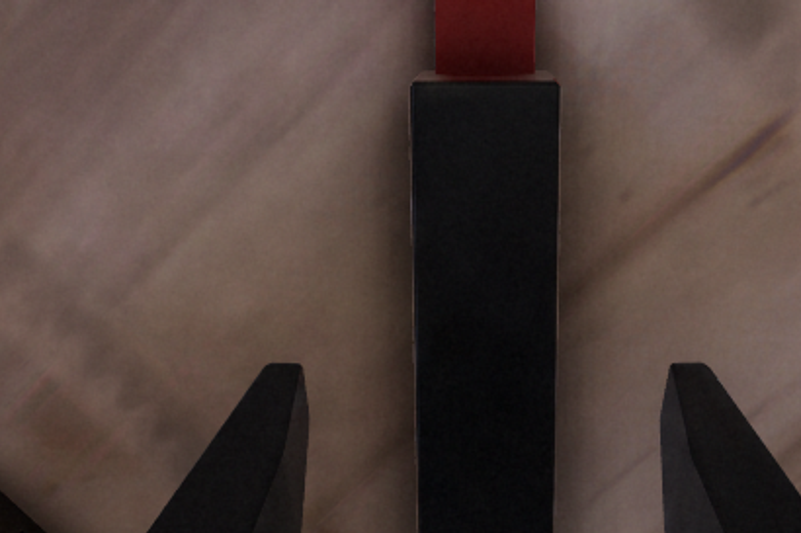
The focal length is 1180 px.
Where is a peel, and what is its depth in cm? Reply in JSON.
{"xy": [512, 328], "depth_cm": 16.2}
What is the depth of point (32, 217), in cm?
17.9
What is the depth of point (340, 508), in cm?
19.2
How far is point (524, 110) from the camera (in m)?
0.15
